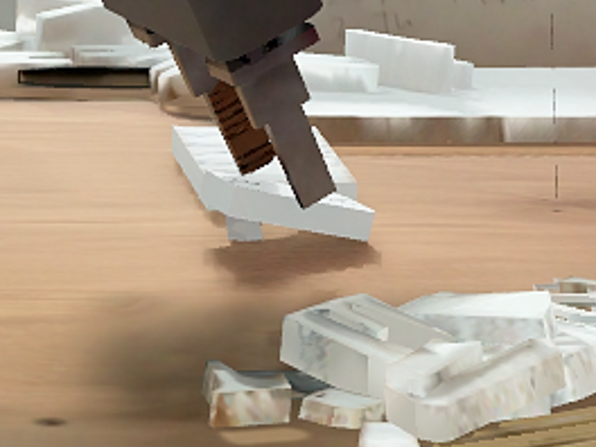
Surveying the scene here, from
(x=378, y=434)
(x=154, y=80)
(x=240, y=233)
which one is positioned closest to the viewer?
(x=378, y=434)

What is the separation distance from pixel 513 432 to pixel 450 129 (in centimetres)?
47.6

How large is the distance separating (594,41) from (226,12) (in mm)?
538

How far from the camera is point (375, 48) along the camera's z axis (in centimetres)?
138.8

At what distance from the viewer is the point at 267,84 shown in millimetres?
1053

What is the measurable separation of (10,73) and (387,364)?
54.5 cm

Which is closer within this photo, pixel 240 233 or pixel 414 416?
pixel 414 416

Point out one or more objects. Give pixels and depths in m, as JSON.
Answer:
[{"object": "white foam letter", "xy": [412, 66], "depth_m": 1.377}]

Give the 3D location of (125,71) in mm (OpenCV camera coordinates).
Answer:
(-87, -77, 1404)

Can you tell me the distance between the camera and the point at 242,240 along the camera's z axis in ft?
3.624

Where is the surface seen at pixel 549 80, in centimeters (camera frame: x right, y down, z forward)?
(12.8, -7.3, 142.3)

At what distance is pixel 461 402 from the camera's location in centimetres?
85.5

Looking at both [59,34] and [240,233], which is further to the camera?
[59,34]

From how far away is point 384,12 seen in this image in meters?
1.491

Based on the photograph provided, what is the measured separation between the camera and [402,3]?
149.1cm

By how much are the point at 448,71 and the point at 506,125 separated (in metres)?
0.061

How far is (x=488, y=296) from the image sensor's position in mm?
944

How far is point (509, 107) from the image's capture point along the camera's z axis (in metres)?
1.344
